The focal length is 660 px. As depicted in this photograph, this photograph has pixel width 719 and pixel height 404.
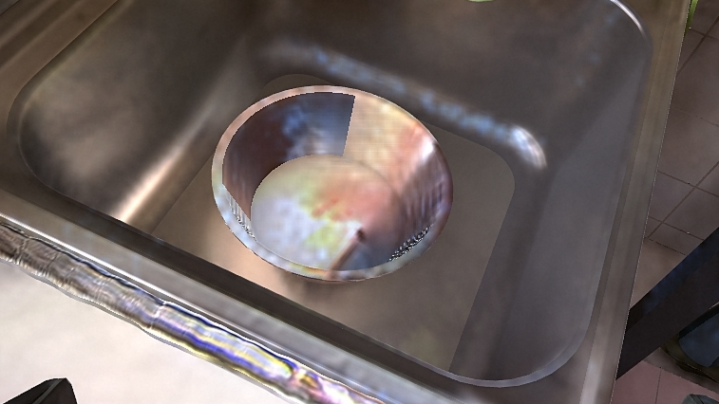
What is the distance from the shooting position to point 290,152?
606 mm

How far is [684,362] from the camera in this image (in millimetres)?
1194

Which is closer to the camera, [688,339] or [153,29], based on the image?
[153,29]

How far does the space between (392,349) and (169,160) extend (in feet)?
1.082

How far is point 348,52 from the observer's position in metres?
0.674

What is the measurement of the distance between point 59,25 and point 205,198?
198mm

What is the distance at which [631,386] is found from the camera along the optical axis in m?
1.075

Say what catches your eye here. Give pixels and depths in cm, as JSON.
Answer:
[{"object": "metal basin", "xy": [387, 186], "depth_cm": 60.9}]

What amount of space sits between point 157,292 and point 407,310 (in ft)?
0.864

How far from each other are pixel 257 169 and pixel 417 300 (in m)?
0.181

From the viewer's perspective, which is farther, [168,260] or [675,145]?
[675,145]

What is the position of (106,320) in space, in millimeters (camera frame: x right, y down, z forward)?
(-123, 57, 319)

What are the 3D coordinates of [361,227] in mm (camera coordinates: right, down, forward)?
(2, 22, 579)

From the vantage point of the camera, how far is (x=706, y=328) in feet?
3.719

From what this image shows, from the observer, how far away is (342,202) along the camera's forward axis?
0.592 metres

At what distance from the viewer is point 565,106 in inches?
23.68

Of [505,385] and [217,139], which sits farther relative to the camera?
[217,139]

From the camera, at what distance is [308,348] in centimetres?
31.5
